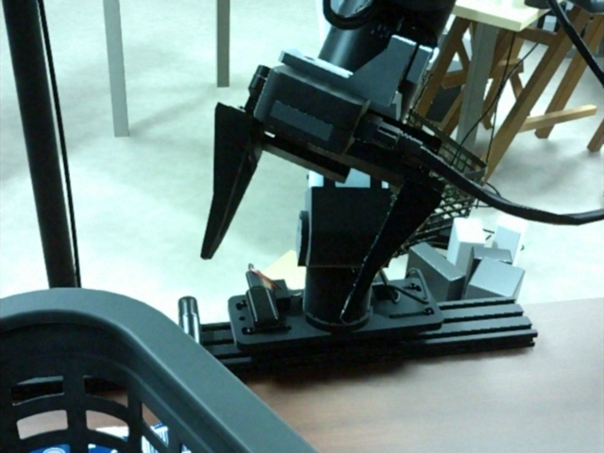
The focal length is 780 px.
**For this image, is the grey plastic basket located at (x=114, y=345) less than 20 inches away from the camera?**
Yes.

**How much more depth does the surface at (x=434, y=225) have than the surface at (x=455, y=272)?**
Around 12.8 inches.

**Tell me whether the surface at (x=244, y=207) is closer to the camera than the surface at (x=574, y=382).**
No.

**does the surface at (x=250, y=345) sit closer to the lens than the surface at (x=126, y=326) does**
No.

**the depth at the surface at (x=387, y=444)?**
Around 26.4 inches.

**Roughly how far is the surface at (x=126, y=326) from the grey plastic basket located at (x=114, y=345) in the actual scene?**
Around 0.7 inches.

